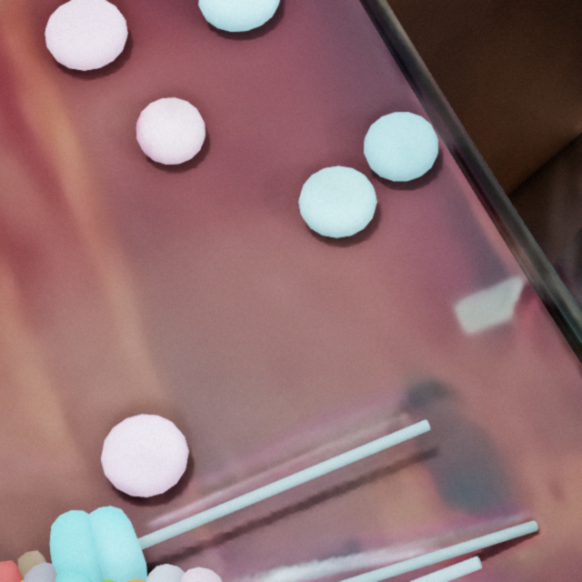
Please tell me the depth of the pale pink marshmallow at x=151, y=453 as seen from the camera. Report lengths in millimeters. Digits only.
Answer:
641
What's the distance to the point at x=22, y=100 from the camera position (millimeters)? Digits only.
Answer:
724
Check whether the distance from the camera to the pale blue marshmallow at x=340, y=204 is below 300 mm. (yes/no)
Answer:
No.
